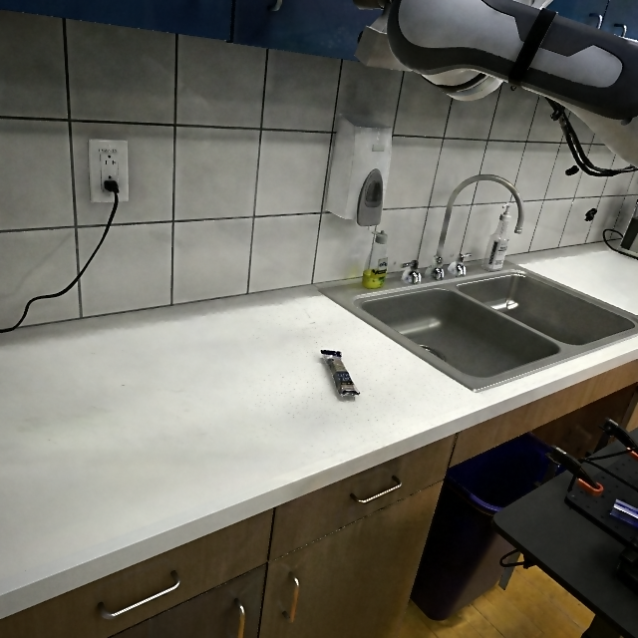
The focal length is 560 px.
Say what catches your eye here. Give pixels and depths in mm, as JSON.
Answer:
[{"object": "dish soap bottle", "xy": [374, 263], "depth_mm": 1525}, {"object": "pump bottle", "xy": [499, 234], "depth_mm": 1805}, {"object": "low door", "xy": [350, 572], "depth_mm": 1113}, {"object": "dispenser", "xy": [372, 199], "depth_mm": 1392}, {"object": "faucet spout", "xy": [466, 183], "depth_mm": 1581}, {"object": "socket", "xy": [115, 166], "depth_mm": 1097}]

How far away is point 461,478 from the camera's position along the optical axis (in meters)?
1.697

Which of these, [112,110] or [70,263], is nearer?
[112,110]

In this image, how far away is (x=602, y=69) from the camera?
0.480 m

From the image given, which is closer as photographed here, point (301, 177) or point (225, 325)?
point (225, 325)

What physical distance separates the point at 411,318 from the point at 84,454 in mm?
1042

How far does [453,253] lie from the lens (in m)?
1.856

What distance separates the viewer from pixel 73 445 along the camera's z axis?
84.0 cm

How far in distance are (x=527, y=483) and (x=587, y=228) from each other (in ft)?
3.879

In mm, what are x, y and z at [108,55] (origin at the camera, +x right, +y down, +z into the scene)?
(-381, -477, 1015)

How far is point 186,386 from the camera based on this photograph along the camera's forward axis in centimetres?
102.0

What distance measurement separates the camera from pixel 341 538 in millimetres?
1038

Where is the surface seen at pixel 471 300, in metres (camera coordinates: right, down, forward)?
(0.436, -0.053, 1.610)

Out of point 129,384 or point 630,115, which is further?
point 129,384

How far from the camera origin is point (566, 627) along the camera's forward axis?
1668mm

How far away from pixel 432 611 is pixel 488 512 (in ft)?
1.508

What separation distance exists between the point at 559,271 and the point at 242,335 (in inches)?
49.84

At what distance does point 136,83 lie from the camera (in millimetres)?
1063
